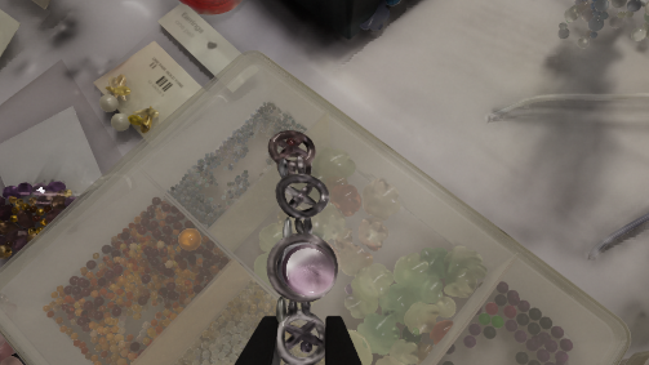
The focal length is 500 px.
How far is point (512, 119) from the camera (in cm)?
23.2
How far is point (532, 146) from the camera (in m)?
0.226
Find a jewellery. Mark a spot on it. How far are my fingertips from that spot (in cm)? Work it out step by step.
Where the fingertips would meet: at (299, 327), depth ≈ 13.0 cm
Jewellery: at (309, 270), depth ≈ 12.8 cm
Ahead = object depth - fingertip depth = 12.8 - 13.0 = -0.2 cm
Right of the fingertips ≈ 0.3 cm
Down from the fingertips ≈ -1.5 cm
Distance = sqrt(ahead^2 + right^2 + down^2) = sqrt((-0.2)^2 + 0.3^2 + (-1.5)^2) = 1.5 cm
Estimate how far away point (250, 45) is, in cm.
25.1
